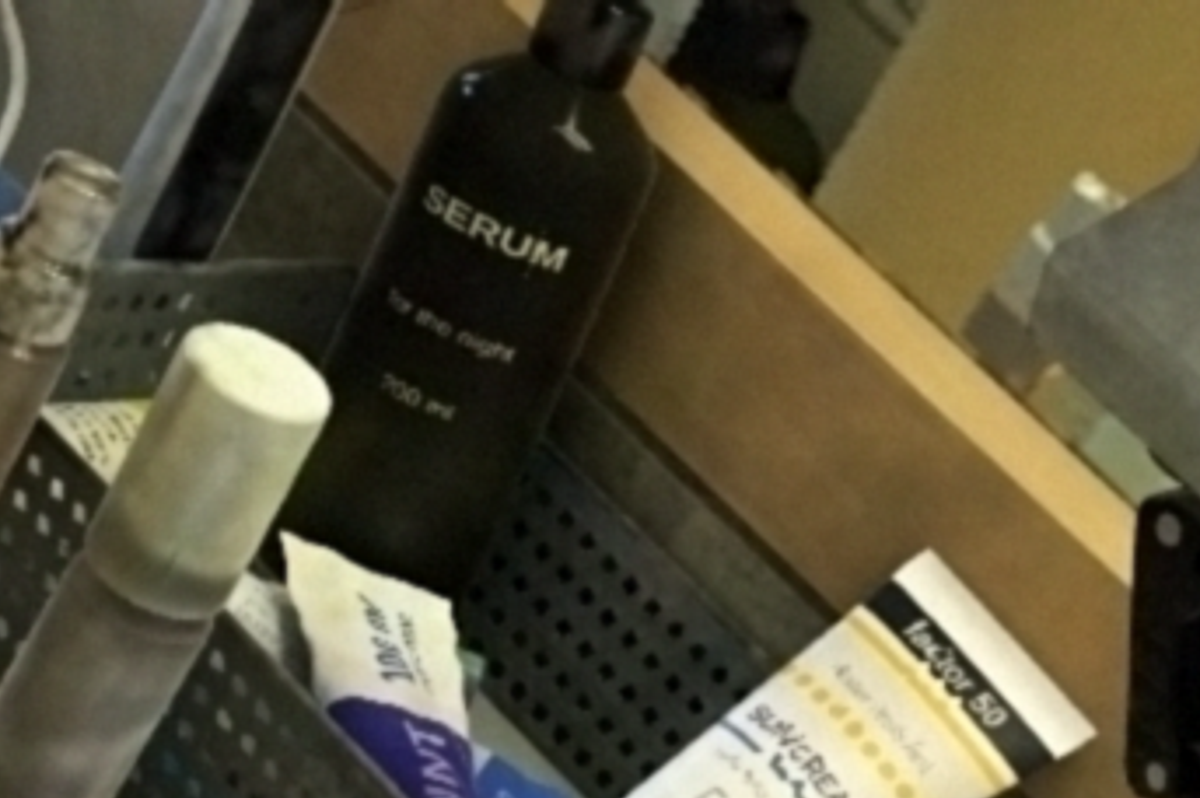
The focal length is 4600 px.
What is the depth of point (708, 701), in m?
1.083
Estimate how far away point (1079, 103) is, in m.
1.034
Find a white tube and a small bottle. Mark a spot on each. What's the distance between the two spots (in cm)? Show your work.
White tube: at (928, 705), depth ≈ 102.6 cm
Small bottle: at (99, 656), depth ≈ 93.9 cm
Offset across the image ≈ 16.6 cm
Depth offset = 102.6 − 93.9 = 8.7 cm
Distance = √(offset across the image² + depth offset²) = √(16.6² + 8.7²) = 18.7 cm
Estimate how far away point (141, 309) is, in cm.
107.5
